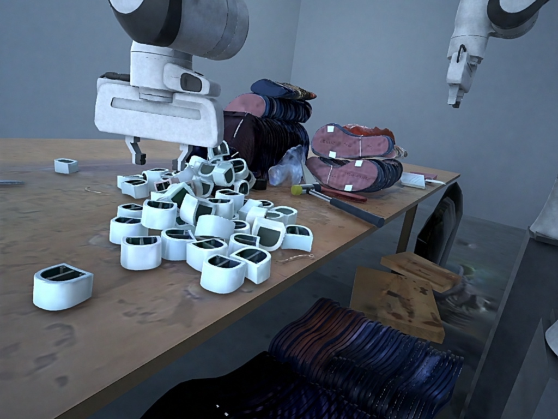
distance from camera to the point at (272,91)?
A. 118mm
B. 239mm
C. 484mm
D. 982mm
D. 982mm
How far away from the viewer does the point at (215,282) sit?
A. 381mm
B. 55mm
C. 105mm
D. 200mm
A. 381mm
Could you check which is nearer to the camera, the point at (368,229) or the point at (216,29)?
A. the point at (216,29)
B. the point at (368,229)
A. the point at (216,29)
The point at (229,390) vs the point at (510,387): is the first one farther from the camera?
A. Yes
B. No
B. No
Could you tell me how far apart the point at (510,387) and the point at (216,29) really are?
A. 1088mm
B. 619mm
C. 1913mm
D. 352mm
A. 1088mm
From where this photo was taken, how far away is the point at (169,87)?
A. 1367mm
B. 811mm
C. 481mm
C. 481mm
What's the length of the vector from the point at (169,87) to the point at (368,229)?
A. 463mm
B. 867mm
A. 463mm
